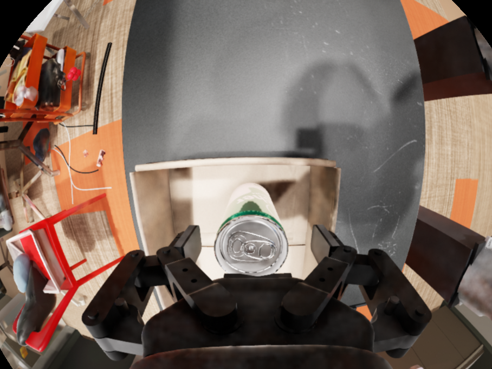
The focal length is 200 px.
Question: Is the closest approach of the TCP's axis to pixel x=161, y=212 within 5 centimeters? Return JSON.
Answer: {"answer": false}

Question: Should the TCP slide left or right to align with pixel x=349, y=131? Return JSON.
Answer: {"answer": "right"}

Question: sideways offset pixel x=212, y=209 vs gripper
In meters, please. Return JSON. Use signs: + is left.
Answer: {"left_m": 0.055}

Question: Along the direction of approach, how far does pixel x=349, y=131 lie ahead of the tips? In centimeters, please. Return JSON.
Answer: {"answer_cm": 11.9}

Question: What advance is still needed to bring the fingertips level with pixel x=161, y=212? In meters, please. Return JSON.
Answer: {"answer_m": 0.061}

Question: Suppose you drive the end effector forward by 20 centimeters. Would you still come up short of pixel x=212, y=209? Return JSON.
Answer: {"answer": false}

